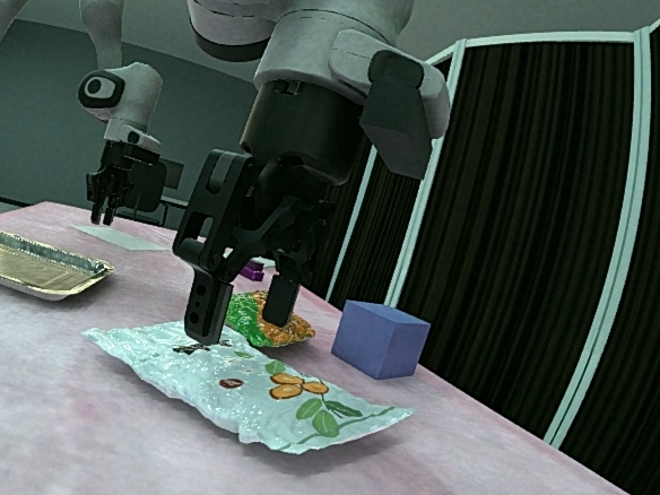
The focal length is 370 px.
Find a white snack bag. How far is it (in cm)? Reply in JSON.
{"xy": [246, 390], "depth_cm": 21.9}
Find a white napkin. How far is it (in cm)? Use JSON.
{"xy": [120, 241], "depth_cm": 71.5}
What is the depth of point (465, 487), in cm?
21.8
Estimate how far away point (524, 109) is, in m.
0.778
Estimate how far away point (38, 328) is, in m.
0.245
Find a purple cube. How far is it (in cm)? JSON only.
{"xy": [378, 327], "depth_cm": 40.3}
